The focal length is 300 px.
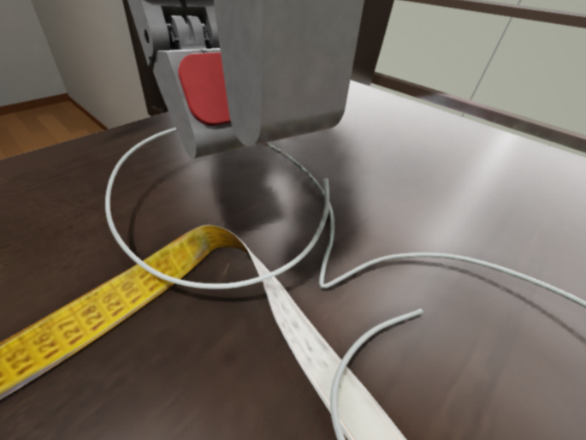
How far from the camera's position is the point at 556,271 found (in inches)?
7.87

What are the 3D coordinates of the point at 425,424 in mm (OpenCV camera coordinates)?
(52, 82, 125)

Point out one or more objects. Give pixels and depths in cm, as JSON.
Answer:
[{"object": "thin white cord", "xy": [328, 206], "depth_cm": 16.2}]

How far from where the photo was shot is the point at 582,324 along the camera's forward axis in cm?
17.2

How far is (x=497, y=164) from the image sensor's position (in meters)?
0.296

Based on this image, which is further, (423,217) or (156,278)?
(423,217)

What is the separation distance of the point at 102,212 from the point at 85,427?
0.131 m

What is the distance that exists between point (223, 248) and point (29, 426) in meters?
0.114

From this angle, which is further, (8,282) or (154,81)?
(154,81)

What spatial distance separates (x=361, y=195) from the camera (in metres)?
0.239

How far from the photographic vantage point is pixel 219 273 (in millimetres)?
167

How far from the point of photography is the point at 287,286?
0.547 ft

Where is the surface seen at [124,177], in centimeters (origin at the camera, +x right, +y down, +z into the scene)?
(-13.2, -3.2, 22.4)

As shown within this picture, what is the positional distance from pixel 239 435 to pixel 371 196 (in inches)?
7.08

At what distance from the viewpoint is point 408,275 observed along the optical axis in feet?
0.602

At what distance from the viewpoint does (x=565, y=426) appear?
132 mm

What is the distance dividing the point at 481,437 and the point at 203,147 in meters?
0.165
